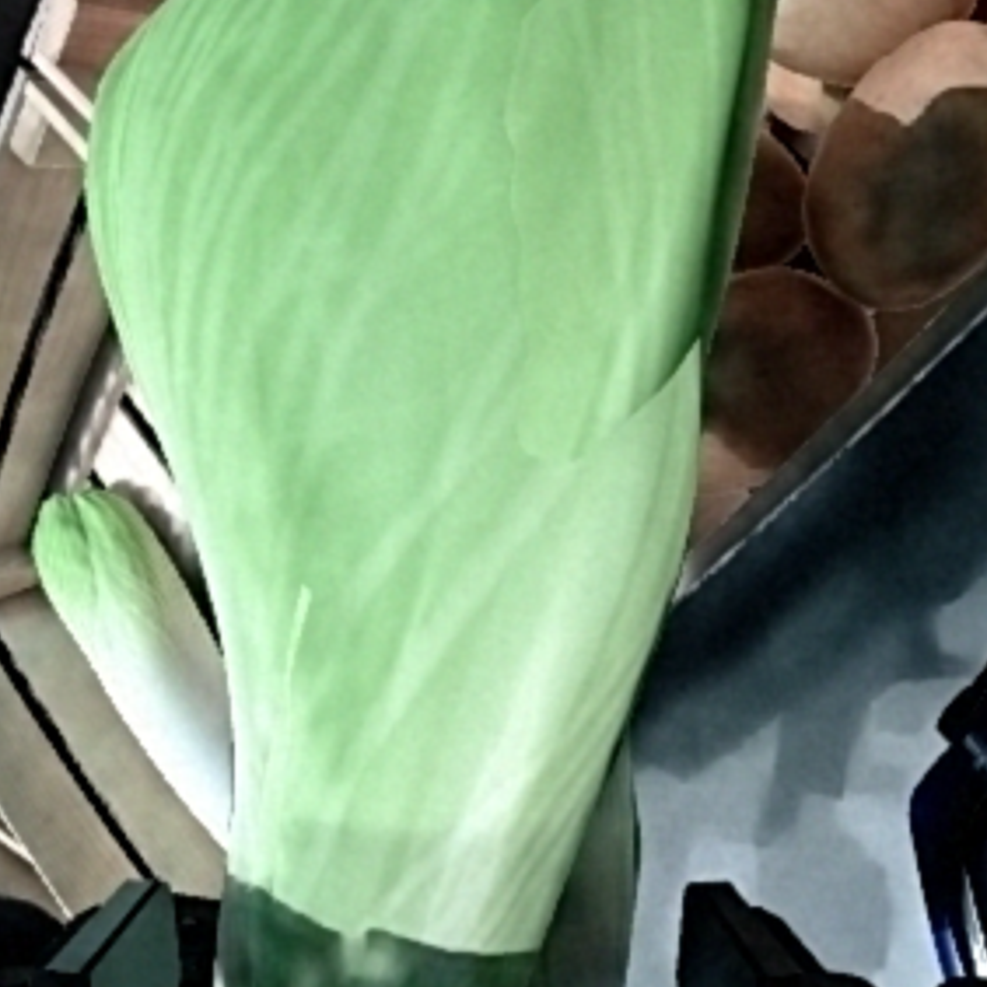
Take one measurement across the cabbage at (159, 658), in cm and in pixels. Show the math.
Actual size ~ 7.3 cm
Edge pixels: (108, 691), (206, 630)
Size in pixels = sqrt((206 - 108)**2 + (691 - 630)**2) = 115 px
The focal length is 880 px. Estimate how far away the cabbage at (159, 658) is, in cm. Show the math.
Depth = focal length * actual size / size in pixels = 880 * 7.3 / 115 = 55.9 cm
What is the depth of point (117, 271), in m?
0.119
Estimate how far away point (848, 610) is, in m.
0.679
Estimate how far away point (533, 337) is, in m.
0.080
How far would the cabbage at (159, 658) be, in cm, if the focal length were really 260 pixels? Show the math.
Depth = focal length * actual size / size in pixels = 260 * 7.3 / 115 = 16.5 cm
